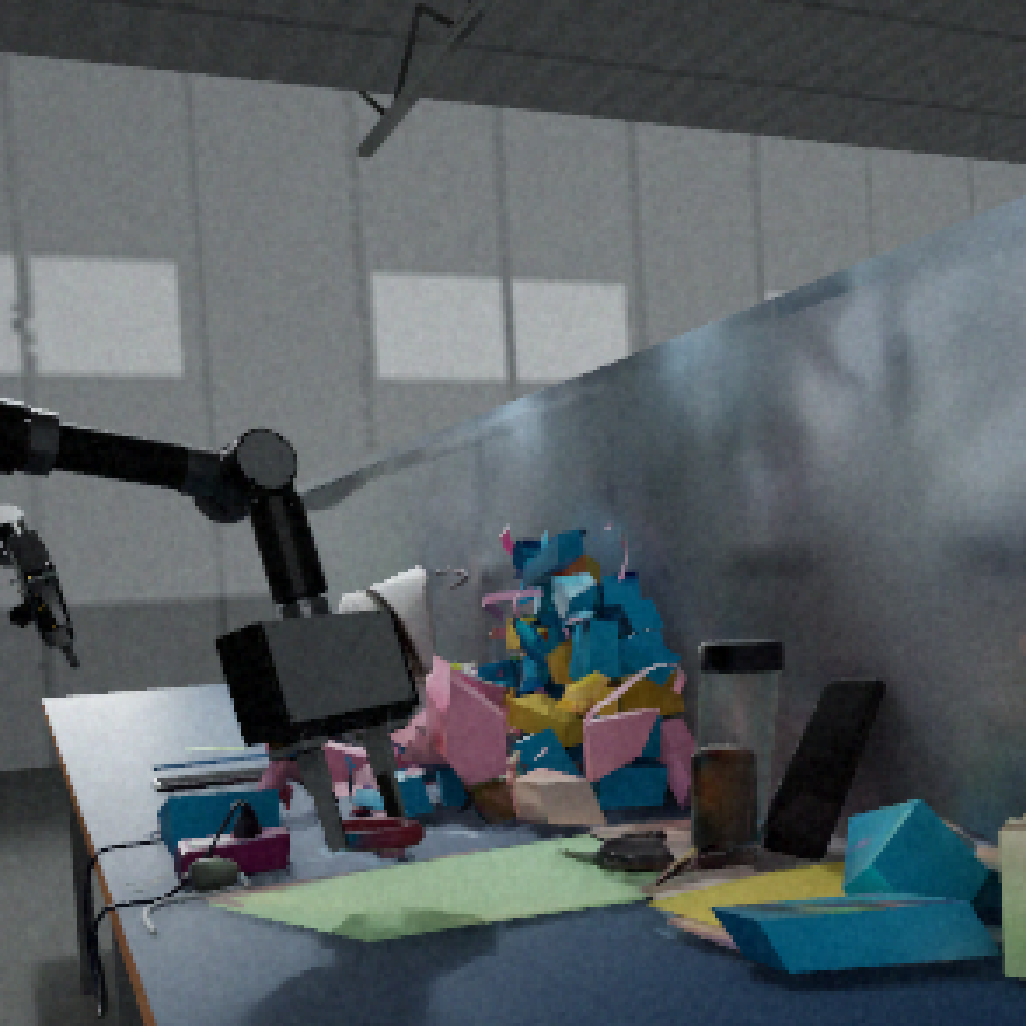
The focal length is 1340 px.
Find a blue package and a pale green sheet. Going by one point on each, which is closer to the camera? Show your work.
Blue package: pixel (804, 940), depth ≈ 81.1 cm
Pale green sheet: pixel (476, 898), depth ≈ 103.6 cm
Comparison: 81.1 < 103.6
Answer: blue package
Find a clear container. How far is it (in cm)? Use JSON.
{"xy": [734, 741], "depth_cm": 111.4}
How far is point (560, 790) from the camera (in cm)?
129.1
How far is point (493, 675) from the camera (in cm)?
160.7
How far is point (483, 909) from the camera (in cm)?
100.1
